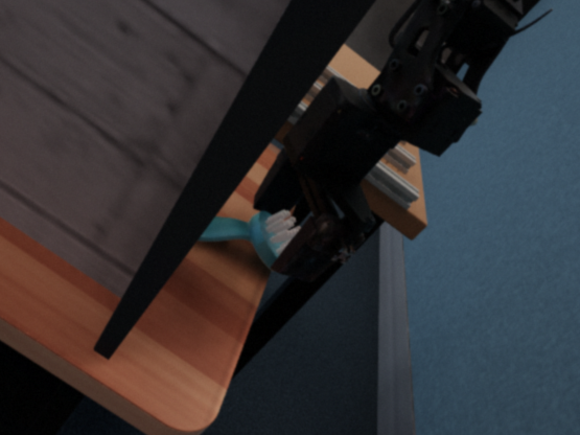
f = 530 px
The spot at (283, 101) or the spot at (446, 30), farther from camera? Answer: spot at (446, 30)
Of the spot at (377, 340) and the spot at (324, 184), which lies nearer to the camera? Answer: spot at (324, 184)
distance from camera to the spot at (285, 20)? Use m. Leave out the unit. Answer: 0.146
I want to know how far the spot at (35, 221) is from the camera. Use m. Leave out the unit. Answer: 0.235
